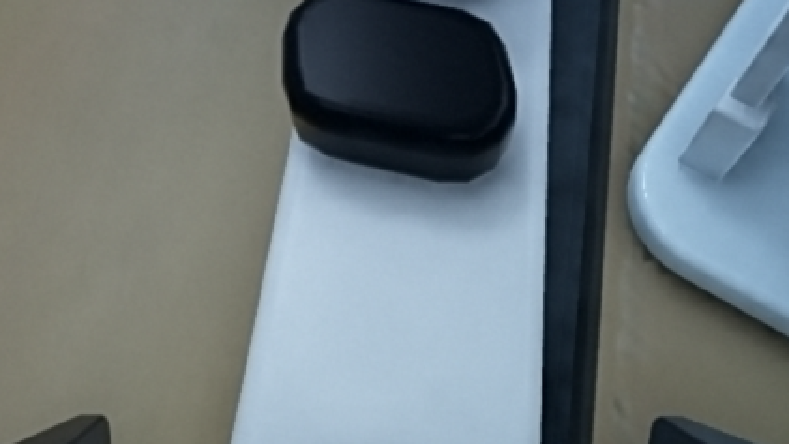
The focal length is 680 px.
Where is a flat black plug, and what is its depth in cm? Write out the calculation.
Location: (452, 113)
Opposite edges: (281, 62), (516, 110)
Apparent size = √((516 − 281)² + (110 − 62)²) = 240 px
True size ≈ 4.3 cm
Distance from the camera = focal length × true size ÷ apparent size = 680 × 4.3 ÷ 240 = 12.2 cm
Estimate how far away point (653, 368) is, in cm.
14.7
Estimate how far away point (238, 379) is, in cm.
15.2
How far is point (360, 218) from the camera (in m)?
0.126
